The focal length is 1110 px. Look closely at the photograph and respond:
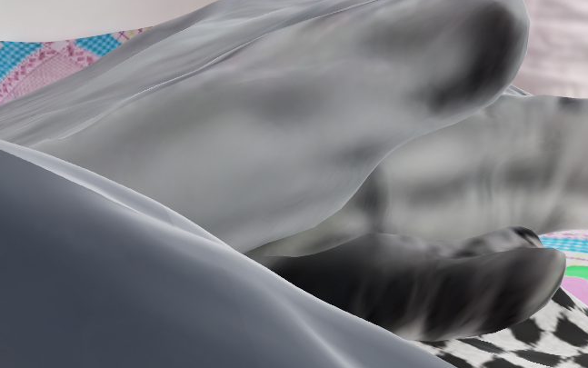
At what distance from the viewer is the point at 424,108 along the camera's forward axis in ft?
0.919

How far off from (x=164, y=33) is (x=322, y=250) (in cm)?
15.1

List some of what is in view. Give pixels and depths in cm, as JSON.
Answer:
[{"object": "grey folded garment", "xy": [395, 64], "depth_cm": 27.6}]

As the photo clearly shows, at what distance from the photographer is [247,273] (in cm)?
14.0

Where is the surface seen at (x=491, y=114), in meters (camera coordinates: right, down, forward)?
(0.057, -0.020, 0.322)

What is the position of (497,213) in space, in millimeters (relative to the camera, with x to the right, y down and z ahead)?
(60, 9, 328)

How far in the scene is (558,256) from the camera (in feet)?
1.056

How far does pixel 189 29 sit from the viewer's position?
1.304 ft

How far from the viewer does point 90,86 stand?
0.370 m

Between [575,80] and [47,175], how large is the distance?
118.3 centimetres

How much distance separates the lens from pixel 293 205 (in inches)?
11.16

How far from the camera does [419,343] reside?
33.2cm

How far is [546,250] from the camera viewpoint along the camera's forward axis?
1.051 ft

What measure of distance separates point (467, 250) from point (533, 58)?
0.982m
